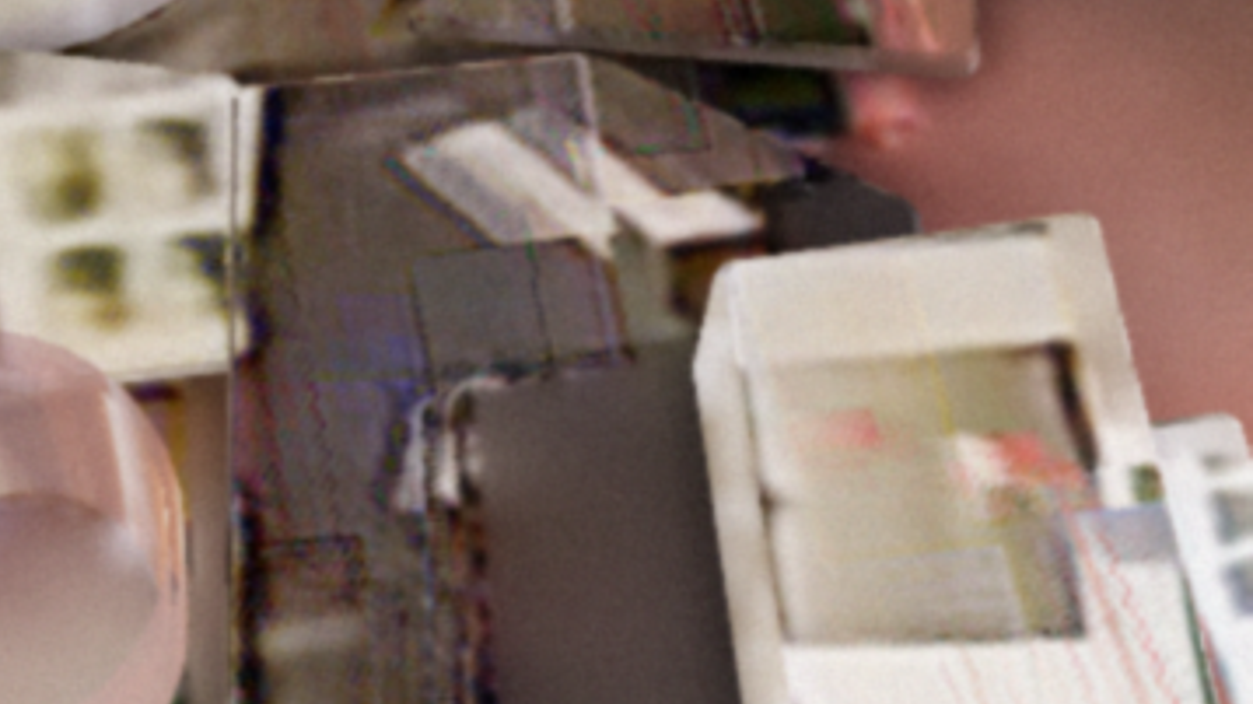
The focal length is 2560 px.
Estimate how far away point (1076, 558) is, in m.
0.410
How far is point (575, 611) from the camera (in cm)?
46.0
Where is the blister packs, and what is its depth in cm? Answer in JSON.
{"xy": [103, 218], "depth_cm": 49.4}
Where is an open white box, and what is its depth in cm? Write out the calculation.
Location: (894, 541)
Edges: (721, 566), (1168, 500)
Apparent size = √((1168 - 721)² + (566 - 500)²) = 452 px
True size ≈ 7.5 cm
Distance from the camera = focal length × true size / apparent size = 2560 × 7.5 / 452 = 42.5 cm
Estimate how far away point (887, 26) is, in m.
0.502
